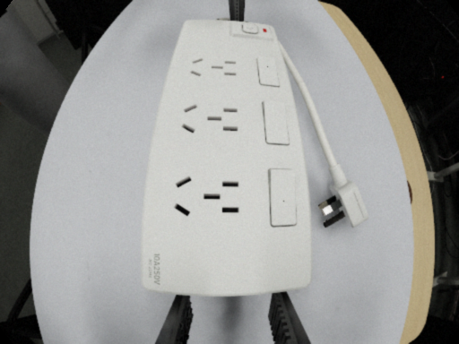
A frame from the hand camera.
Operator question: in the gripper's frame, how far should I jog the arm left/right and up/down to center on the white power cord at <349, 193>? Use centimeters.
Right: 8.9 centimeters / up: 5.4 centimeters.
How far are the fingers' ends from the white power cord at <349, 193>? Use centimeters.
About 11.3 centimeters.
